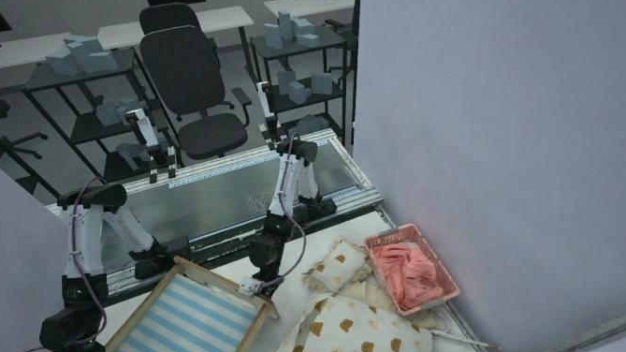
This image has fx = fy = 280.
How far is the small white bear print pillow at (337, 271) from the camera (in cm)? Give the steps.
Physical size ≈ 23.6 cm
Edge pixels: (318, 291), (363, 246)
Apparent size = √((363 − 318)² + (291 − 246)²) = 64 px
Depth = focal length × physical size ÷ apparent size = 280 × 23.6 ÷ 64 = 103.2 cm
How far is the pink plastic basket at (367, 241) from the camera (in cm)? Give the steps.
Physical size ≈ 30.2 cm
Edge pixels: (384, 230), (431, 306)
Apparent size = √((431 − 384)² + (306 − 230)²) = 89 px
Depth = focal length × physical size ÷ apparent size = 280 × 30.2 ÷ 89 = 95.0 cm
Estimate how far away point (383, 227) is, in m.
1.169
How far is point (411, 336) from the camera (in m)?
0.810
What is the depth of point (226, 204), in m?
1.280
